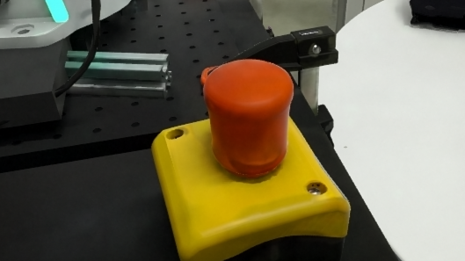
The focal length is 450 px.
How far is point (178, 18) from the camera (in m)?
0.45
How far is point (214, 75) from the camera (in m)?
0.19
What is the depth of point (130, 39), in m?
0.41
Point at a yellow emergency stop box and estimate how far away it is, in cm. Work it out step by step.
Position in the image: (262, 255)
Edges: (176, 245), (347, 200)
Apparent span = √((347 − 176)² + (245 − 200)²) = 177 px
Real span ≈ 7.5 cm
Distance = focal length × real span / apparent span = 450 × 7.5 / 177 = 19.1 cm
